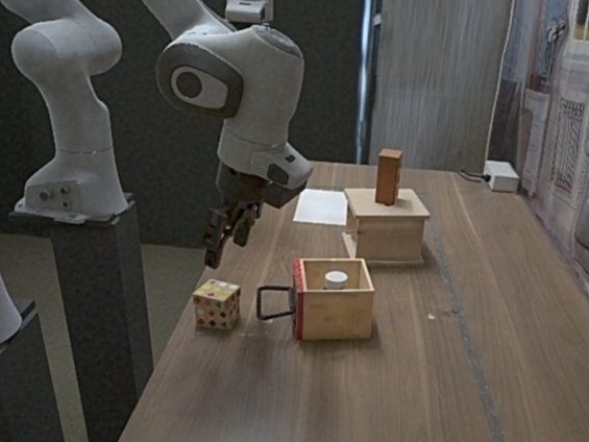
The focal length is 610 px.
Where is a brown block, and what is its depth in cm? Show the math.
Location: (384, 180)
Opposite edges: (385, 204), (391, 150)
Apparent span = sqrt((391 - 385)^2 + (204 - 150)^2) = 54 px
True span: about 10.7 cm
Depth = focal length * true span / apparent span = 610 * 10.7 / 54 = 120.9 cm
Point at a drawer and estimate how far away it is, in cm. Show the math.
Location: (319, 313)
Opposite edges: (256, 299), (373, 299)
Apparent span = 373 - 256 = 117 px
True span: about 19.4 cm
Depth = focal length * true span / apparent span = 610 * 19.4 / 117 = 101.1 cm
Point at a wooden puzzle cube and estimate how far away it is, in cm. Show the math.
Location: (219, 298)
Opposite edges: (214, 328), (217, 280)
Apparent span = sqrt((217 - 214)^2 + (328 - 280)^2) = 48 px
True span: about 7.9 cm
Depth = focal length * true span / apparent span = 610 * 7.9 / 48 = 100.4 cm
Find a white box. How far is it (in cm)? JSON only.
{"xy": [501, 178], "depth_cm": 166.7}
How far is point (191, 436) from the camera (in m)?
0.763
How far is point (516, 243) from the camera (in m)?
1.384
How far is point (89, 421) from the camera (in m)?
1.554
